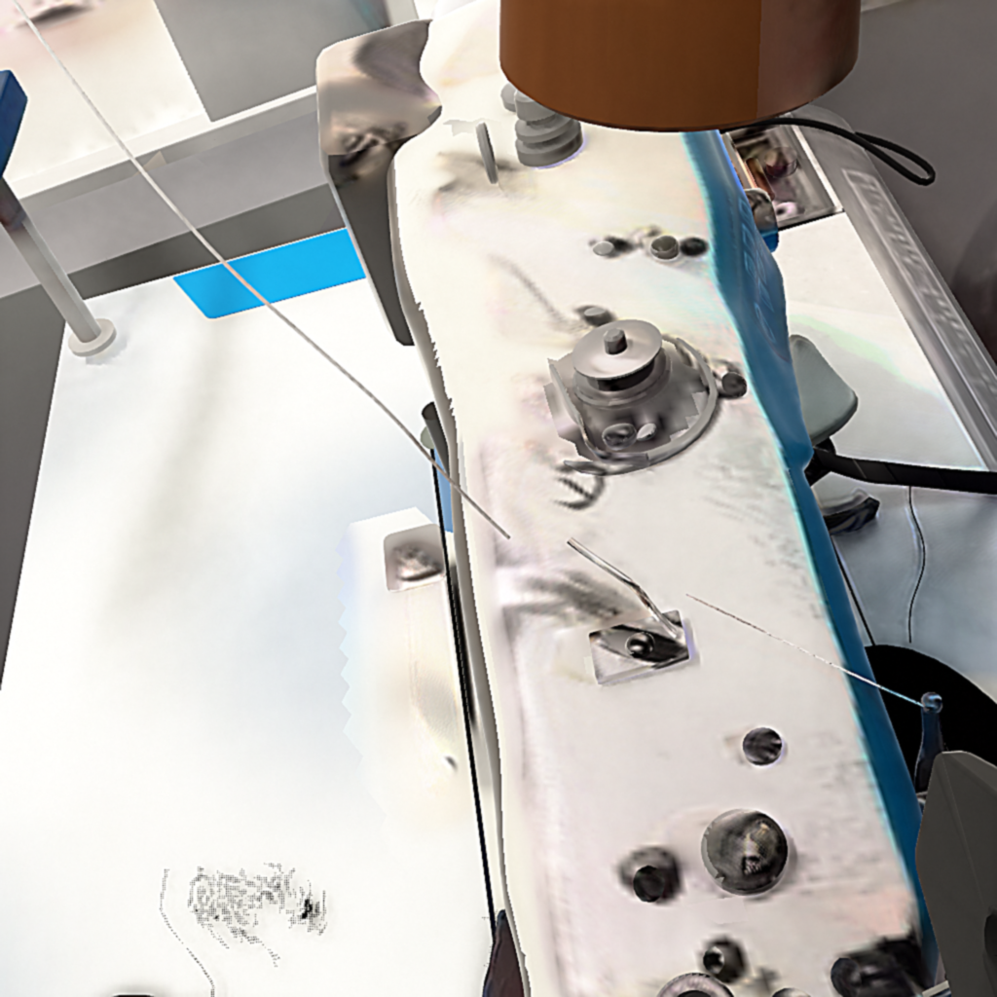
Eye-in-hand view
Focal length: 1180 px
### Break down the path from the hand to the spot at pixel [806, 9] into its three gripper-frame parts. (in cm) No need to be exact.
right 7, then up 6, then forward 18

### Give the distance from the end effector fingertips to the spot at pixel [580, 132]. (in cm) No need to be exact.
34

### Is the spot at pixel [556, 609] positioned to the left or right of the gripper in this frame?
right

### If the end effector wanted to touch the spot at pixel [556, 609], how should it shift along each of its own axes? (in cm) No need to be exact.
right 2, then down 8, then forward 16

